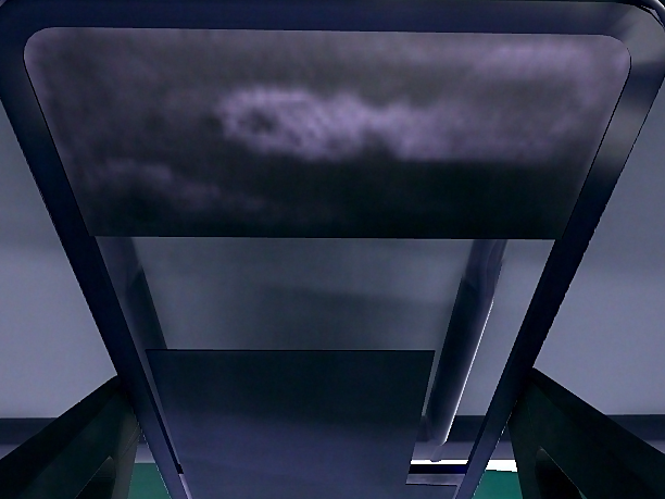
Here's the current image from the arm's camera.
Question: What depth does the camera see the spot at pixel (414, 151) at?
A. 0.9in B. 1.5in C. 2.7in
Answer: C

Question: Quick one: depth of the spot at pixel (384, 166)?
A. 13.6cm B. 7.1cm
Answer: B

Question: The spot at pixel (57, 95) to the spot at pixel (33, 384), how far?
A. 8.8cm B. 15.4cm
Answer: B

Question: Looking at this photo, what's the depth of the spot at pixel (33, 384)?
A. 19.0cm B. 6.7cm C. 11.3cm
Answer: A

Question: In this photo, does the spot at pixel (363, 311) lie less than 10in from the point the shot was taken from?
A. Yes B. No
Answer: A

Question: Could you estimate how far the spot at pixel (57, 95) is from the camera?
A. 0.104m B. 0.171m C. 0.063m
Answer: C

